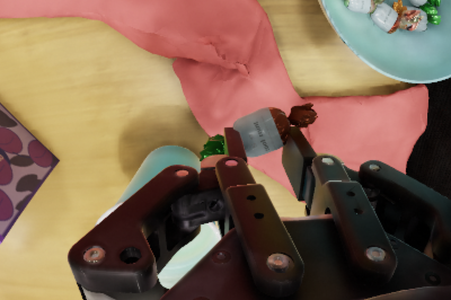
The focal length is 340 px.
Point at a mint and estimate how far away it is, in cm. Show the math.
Pixel: (258, 130)
Endpoints: (269, 107), (285, 144)
Size in the image = √((285 − 269)² + (144 − 107)²) = 40 px
Real size ≈ 2.0 cm
Depth = focal length × real size / size in the image = 340 × 2.0 / 40 = 17.0 cm
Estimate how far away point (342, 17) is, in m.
0.238
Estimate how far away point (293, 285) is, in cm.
7.1
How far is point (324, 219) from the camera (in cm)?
9.9
